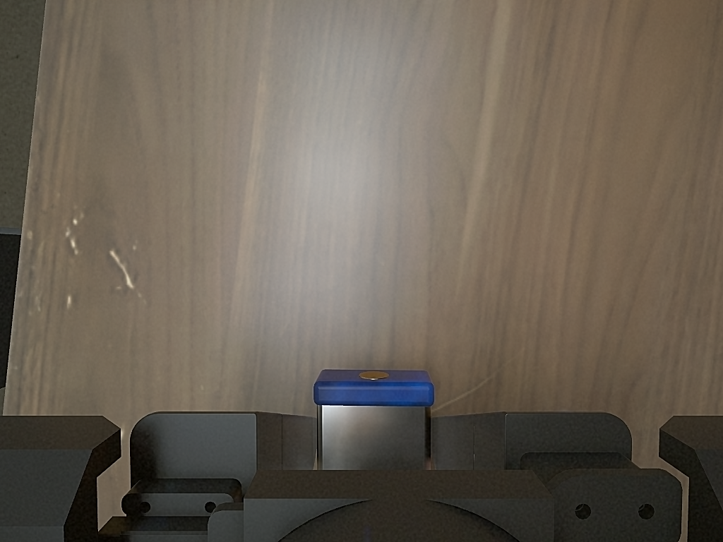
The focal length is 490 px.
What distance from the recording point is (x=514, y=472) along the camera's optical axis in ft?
0.279

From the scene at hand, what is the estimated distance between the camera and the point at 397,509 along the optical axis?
7.3 centimetres

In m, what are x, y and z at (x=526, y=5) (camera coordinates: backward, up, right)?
(-0.229, 0.123, 0.076)

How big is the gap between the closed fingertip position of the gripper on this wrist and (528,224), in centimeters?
11.9

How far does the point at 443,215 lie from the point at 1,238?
0.400 metres

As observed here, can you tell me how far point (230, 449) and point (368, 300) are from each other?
0.131m

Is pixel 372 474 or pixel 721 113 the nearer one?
pixel 372 474

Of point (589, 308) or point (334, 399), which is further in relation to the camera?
point (589, 308)

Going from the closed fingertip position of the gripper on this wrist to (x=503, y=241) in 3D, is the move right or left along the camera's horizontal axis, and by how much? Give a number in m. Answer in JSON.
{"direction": "right", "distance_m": 0.061}

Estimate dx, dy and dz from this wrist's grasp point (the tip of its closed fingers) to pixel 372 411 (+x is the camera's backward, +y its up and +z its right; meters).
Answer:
(0.012, 0.010, -0.002)

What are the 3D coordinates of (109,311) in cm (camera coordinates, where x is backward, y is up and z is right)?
(-24.1, -2.0, -12.3)

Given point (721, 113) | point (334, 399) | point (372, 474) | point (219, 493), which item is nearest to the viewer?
point (372, 474)

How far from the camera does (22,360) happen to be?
244 mm

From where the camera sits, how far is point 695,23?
22.6cm

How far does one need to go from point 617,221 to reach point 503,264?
0.056m

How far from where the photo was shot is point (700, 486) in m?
0.088

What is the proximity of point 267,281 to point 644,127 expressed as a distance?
19.1 centimetres

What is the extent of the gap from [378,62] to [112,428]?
195 mm

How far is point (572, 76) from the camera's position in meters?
0.229

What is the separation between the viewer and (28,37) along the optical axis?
3.666 feet

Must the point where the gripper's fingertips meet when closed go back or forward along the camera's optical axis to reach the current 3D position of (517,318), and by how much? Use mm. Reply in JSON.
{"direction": "forward", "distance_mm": 51}

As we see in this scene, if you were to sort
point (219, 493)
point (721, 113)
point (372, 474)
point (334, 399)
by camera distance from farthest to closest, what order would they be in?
1. point (721, 113)
2. point (334, 399)
3. point (219, 493)
4. point (372, 474)

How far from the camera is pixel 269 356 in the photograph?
23.9 centimetres

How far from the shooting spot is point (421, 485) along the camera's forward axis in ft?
0.263

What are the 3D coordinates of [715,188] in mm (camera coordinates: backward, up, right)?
(-228, 38, 164)

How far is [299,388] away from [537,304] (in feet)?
0.397

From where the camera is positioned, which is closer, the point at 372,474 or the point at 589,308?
the point at 372,474
